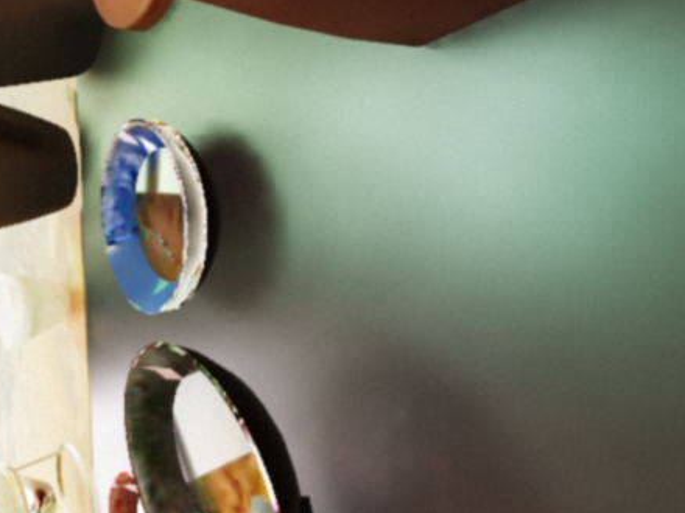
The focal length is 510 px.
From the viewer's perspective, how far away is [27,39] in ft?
0.80

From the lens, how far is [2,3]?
22.3 cm

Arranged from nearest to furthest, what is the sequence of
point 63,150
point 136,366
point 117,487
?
point 136,366 → point 117,487 → point 63,150

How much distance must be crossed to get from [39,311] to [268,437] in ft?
0.95

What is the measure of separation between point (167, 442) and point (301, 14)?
147 mm

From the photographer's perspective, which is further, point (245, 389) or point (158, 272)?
point (158, 272)

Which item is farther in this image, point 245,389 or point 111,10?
point 111,10

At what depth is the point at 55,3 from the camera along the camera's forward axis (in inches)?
9.68

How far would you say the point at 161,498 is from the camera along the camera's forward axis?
0.580ft

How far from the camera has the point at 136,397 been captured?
17.1 cm

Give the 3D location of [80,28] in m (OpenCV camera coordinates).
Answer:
(-0.150, -0.130, 0.265)

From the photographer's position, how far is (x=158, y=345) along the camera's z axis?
14.6 cm

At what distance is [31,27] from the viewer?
0.792 ft

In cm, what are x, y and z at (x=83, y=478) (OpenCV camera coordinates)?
(-20.0, 17.0, 38.0)

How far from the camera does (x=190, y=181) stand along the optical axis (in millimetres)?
190

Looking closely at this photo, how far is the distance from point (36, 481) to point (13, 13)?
34.0cm

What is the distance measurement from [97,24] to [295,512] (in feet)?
0.91
